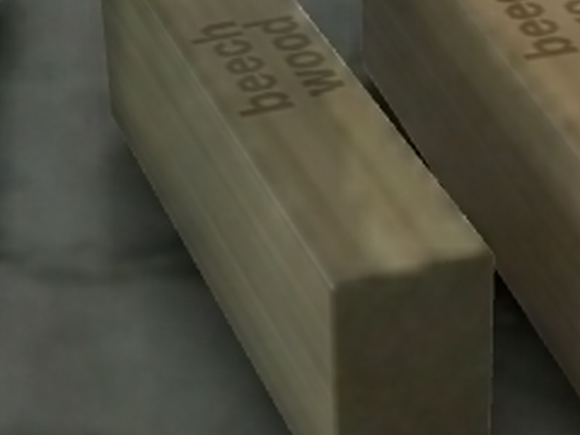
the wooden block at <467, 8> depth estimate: 21.3 cm
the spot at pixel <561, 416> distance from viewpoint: 20.0 cm
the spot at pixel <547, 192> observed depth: 19.9 cm
